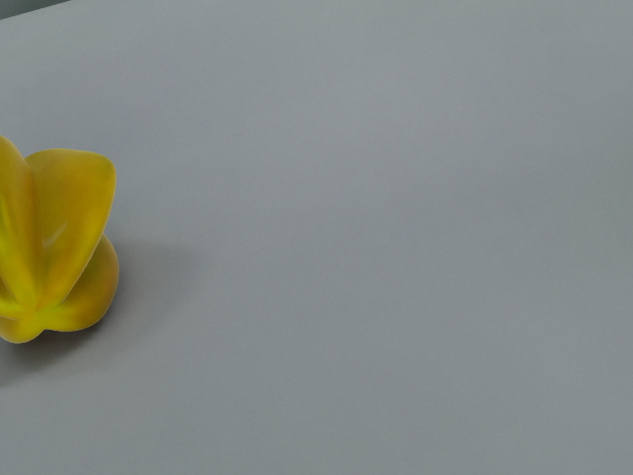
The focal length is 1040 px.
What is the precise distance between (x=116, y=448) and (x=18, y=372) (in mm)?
82

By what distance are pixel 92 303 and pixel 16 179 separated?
57 mm

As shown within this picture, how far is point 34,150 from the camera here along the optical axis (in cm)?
62.5

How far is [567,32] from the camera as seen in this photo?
52.5cm

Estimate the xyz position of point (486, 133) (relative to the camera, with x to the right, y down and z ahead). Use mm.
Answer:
(74, -45, 452)

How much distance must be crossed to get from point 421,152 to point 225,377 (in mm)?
154

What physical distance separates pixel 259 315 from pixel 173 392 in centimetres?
4.5

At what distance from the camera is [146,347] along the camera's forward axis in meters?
0.387

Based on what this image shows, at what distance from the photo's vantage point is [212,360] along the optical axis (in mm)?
365

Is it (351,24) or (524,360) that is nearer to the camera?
(524,360)

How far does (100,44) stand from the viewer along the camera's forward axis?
795mm

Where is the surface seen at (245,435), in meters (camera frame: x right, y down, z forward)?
(-0.022, 0.061, 0.322)

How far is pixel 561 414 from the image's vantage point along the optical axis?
284mm

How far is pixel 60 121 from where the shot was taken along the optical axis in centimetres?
65.8

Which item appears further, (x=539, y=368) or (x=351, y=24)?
(x=351, y=24)

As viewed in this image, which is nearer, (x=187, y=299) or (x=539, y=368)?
(x=539, y=368)

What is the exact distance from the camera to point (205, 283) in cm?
41.5

